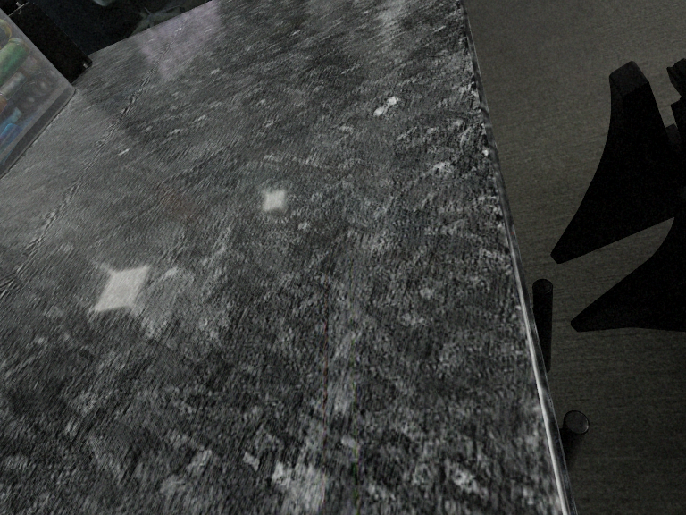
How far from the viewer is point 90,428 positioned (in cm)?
13.3

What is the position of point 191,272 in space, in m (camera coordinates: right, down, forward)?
(-0.058, 0.006, 0.158)

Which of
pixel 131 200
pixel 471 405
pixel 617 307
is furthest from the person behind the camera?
pixel 131 200

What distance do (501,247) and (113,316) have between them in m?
0.149

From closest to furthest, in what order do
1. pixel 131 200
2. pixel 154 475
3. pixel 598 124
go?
pixel 154 475 < pixel 131 200 < pixel 598 124

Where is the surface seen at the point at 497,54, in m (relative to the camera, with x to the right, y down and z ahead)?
(0.664, -0.869, 1.586)

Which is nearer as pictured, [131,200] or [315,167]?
[315,167]

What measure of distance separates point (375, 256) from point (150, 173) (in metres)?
0.157

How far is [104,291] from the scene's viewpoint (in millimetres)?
174

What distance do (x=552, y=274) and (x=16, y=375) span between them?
1.051 meters

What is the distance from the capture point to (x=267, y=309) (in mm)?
130

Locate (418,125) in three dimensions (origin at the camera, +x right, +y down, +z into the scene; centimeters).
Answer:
(3.1, -5.3, 15.2)

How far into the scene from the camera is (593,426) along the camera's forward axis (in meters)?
0.753

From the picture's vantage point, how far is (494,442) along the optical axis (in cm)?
8.1

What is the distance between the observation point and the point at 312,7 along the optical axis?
26.9cm

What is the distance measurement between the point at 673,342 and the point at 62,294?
1039 millimetres

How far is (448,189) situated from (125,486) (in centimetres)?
13.0

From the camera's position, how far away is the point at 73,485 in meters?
0.123

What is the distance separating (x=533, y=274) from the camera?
0.988 meters

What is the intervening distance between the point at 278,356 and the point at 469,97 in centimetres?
12.0

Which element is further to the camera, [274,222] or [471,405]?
[274,222]

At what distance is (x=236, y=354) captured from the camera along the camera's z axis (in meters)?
0.125

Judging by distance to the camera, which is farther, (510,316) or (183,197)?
(183,197)
